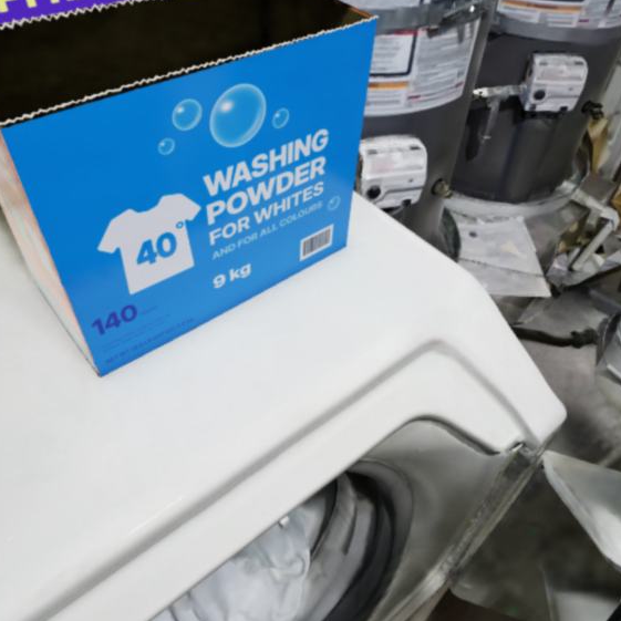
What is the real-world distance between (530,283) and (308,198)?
95.2 cm

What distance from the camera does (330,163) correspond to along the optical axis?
1.577 feet

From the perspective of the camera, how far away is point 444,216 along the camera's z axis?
140.0 cm

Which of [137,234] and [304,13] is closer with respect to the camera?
[137,234]

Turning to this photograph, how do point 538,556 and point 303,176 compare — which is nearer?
point 303,176

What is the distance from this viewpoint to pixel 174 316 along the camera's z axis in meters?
0.47

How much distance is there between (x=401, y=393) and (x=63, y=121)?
357 mm

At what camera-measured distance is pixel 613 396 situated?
5.095 ft

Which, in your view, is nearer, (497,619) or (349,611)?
(349,611)

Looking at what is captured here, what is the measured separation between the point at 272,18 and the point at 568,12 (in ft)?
3.03

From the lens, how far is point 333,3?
0.43 m

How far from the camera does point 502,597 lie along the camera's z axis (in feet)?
2.49

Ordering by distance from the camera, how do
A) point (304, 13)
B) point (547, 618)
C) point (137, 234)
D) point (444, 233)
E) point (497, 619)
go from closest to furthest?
point (137, 234)
point (304, 13)
point (547, 618)
point (497, 619)
point (444, 233)

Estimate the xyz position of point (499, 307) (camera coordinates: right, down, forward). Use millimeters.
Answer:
(469, -10, 1333)

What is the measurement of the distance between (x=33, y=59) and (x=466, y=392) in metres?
0.48

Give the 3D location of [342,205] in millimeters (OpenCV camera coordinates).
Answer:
(32, -106, 535)

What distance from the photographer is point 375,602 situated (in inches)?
30.54

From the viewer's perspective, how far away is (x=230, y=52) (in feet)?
1.67

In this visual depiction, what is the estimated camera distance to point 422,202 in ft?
3.50

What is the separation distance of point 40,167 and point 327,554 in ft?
2.31

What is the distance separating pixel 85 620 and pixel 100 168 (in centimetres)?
30.2

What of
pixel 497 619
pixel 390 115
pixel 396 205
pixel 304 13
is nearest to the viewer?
pixel 304 13

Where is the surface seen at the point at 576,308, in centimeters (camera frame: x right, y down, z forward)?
(90.2, -1.0, 182.8)
